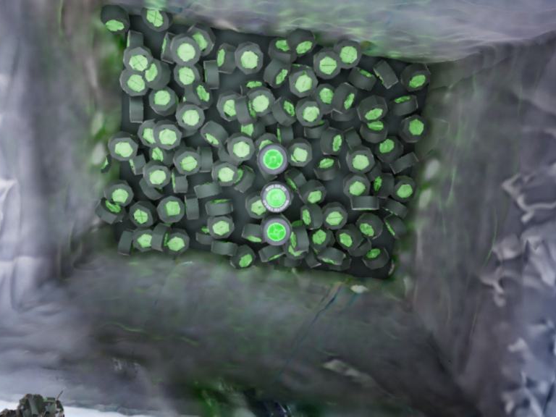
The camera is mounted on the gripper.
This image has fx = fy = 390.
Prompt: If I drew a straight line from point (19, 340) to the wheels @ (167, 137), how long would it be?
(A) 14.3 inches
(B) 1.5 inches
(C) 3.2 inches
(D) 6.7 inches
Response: A

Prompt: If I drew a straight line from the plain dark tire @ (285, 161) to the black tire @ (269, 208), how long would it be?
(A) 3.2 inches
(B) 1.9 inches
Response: A

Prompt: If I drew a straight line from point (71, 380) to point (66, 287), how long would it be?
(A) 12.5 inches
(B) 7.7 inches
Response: B

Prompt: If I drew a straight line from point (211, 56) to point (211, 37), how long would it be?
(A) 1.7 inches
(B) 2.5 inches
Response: B

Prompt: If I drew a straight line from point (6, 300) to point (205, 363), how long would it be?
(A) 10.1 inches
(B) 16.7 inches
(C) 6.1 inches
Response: A

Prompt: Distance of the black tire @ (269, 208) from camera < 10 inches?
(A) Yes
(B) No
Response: B

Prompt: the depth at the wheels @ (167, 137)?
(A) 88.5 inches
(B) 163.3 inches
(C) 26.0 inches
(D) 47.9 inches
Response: C

